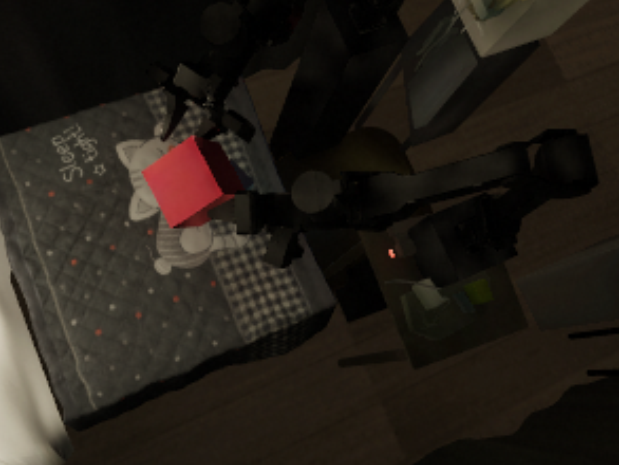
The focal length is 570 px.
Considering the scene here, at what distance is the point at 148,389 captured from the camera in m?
0.94

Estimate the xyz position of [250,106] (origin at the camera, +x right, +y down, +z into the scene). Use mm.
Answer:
(-114, -241, 1093)

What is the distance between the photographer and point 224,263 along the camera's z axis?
100.4 centimetres

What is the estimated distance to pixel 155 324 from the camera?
37.33 inches

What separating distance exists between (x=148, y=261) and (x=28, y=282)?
20.0 cm

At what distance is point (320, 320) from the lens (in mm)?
1067

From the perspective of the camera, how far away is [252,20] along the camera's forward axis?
2.766 ft

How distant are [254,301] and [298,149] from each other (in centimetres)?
74.2

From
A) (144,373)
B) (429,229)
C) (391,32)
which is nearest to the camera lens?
(144,373)

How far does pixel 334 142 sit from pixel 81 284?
948 mm

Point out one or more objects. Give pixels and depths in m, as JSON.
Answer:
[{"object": "red cube", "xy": [195, 180], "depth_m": 0.834}]

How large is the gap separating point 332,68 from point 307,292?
53.3 centimetres

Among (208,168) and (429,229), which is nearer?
(208,168)

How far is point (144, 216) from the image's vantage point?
994 millimetres

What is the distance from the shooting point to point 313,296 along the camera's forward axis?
102.5 centimetres

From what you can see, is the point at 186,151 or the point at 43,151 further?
the point at 43,151

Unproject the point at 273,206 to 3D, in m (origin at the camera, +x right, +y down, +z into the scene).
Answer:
(-0.053, -0.038, 0.828)

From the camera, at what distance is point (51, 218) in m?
0.96
